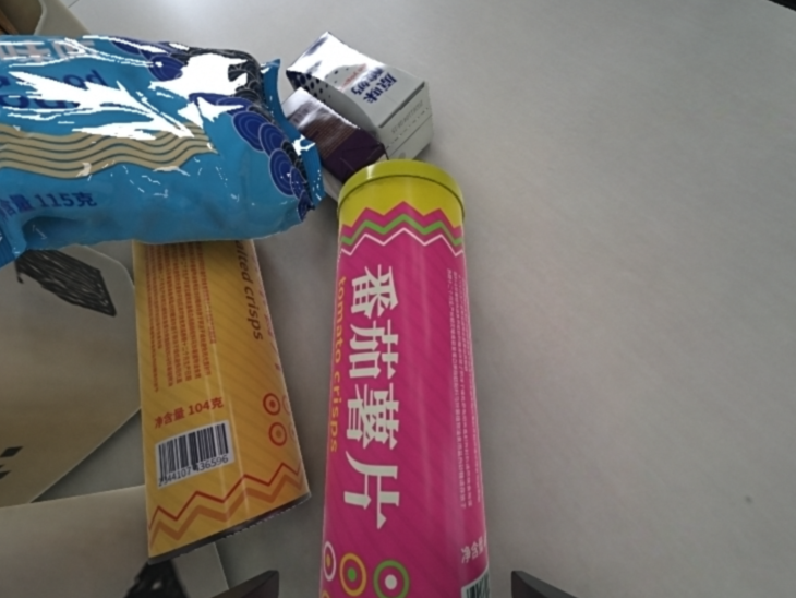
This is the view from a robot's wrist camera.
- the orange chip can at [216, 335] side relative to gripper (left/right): left
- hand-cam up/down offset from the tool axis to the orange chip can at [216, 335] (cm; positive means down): -9.4
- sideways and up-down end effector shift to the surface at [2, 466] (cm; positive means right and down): [-22.2, -2.1]
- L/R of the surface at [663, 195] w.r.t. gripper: right
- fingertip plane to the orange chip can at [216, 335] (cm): 2.6
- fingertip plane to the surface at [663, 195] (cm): 4.6
